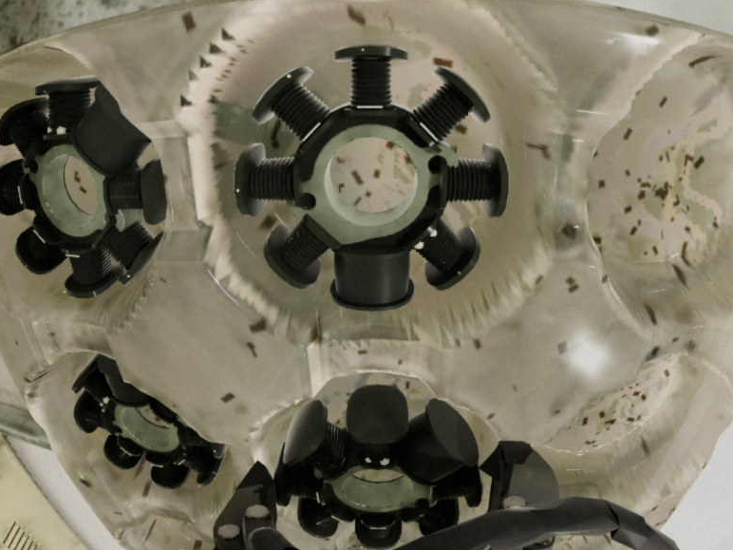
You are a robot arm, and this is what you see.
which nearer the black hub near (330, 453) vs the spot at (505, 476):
the spot at (505, 476)
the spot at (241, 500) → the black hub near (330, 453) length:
3.8 centimeters
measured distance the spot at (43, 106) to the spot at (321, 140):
12.0 centimeters
